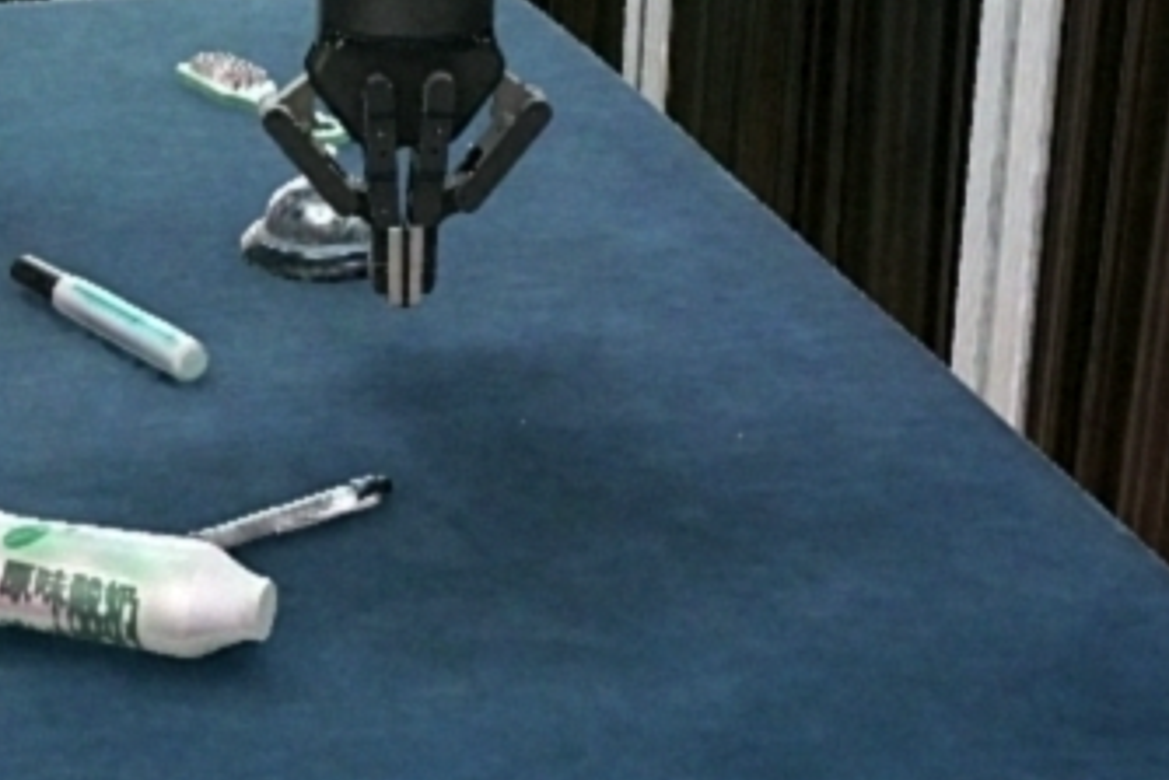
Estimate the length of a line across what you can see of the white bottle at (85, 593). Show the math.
Actual span ≈ 3.7 cm
Opposite edges: (79, 636), (96, 528)
Apparent span = sqrt((96 - 79)^2 + (636 - 528)^2) = 109 px
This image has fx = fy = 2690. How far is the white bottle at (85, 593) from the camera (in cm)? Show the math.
Distance = focal length * actual span / apparent span = 2690 * 3.7 / 109 = 91.3 cm
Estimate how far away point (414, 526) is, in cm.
102.7
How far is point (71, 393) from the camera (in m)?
1.152
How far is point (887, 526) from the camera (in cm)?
102.1
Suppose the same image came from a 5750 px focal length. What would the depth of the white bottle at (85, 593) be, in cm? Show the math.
Distance = focal length * actual span / apparent span = 5750 * 3.7 / 109 = 195.2 cm
